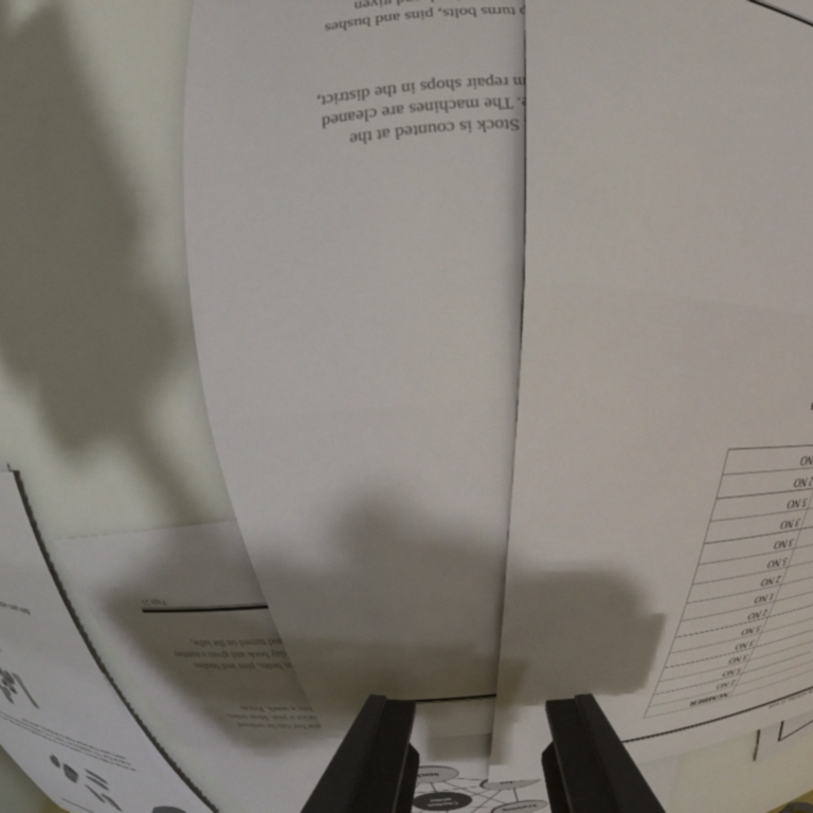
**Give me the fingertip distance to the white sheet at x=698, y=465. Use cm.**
8.9 cm

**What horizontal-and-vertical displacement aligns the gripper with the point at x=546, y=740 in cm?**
right: 2.4 cm; down: 3.3 cm

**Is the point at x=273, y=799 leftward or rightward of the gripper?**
left

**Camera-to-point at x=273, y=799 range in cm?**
14.9 cm

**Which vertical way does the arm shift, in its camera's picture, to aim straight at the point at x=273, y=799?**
down

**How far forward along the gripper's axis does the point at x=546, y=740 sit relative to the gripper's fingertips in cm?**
3.7 cm

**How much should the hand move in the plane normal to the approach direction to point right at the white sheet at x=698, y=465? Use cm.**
right: 5.4 cm; up: 7.0 cm

